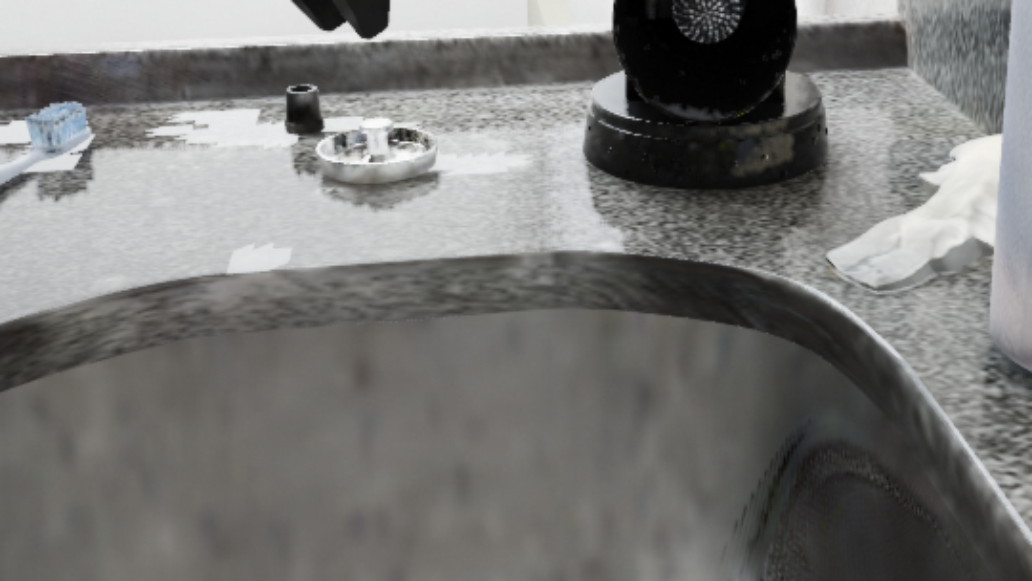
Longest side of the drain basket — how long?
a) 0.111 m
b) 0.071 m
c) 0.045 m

c)

